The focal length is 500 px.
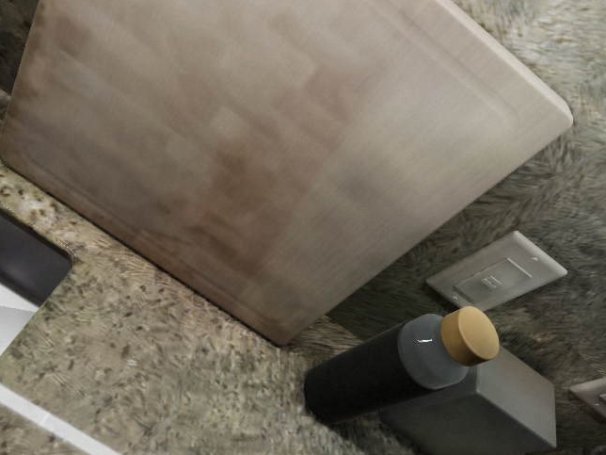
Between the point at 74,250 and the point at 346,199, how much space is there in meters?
0.287

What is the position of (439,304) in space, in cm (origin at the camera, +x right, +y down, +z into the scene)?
(15.3, 8.7, 58.2)

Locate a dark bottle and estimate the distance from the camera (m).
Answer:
(388, 379), 0.480 m

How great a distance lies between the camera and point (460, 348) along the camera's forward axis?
1.416 ft

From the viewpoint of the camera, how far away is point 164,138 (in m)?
0.449

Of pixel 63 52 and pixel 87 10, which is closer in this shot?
pixel 87 10

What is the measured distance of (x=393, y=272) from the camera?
0.568 m

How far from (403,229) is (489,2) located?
186 millimetres

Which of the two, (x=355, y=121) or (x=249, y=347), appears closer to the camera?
(x=355, y=121)

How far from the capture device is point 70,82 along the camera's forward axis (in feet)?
1.423

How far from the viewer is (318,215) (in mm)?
465

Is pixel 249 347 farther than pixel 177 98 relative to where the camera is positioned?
Yes

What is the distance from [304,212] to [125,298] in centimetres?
21.2

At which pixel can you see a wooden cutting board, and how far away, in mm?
[400,119], 396 mm

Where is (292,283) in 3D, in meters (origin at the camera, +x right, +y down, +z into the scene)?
(-0.012, 0.058, 0.522)

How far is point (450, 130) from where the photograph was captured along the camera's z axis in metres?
0.394

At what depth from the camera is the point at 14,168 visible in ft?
1.664

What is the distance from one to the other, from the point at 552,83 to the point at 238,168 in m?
0.253

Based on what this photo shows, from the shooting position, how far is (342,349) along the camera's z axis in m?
0.647
